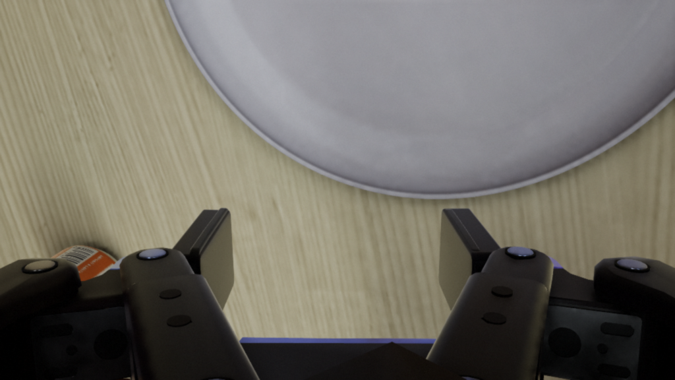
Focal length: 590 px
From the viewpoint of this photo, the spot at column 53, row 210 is three hundred seventy-nine millimetres away.
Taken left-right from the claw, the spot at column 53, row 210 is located one hundred eighty-three millimetres to the left.
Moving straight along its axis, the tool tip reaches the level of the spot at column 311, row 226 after one hundred sixty-three millimetres.
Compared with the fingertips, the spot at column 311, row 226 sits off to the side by fifteen millimetres to the left.
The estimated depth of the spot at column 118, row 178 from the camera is three hundred fifty-six millimetres.
